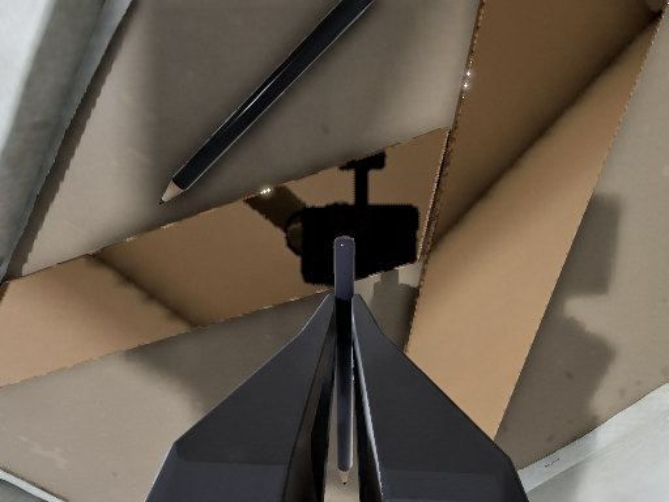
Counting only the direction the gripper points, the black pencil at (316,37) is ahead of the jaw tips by 4.5 cm.
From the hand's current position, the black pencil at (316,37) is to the left.
